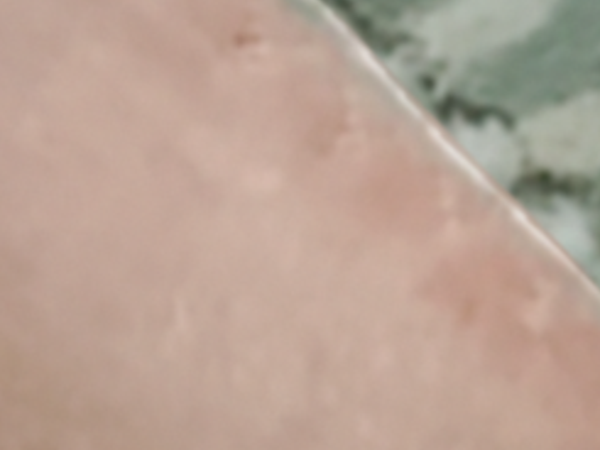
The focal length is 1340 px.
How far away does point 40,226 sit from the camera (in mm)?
146

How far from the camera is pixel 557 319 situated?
0.158 m

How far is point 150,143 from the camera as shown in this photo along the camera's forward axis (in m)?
0.148

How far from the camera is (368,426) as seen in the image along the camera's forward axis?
0.154m

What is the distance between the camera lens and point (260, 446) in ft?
0.497

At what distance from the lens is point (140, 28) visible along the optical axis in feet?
0.484

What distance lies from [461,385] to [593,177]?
2.9cm

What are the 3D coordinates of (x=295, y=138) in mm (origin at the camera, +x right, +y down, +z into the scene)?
(-1, -10, 151)

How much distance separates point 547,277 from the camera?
15.7cm

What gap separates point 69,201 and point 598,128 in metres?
0.062

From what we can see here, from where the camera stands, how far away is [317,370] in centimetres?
15.3

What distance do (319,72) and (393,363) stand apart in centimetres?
3.4

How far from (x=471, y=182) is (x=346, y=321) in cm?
2.2

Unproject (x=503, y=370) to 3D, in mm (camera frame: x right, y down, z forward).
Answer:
(24, 17, 157)

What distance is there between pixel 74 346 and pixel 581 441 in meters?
0.061

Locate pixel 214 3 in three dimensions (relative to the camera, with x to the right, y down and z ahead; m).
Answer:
(-0.009, -0.024, 0.149)

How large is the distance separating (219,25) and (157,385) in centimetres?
4.0

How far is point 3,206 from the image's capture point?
5.72 inches
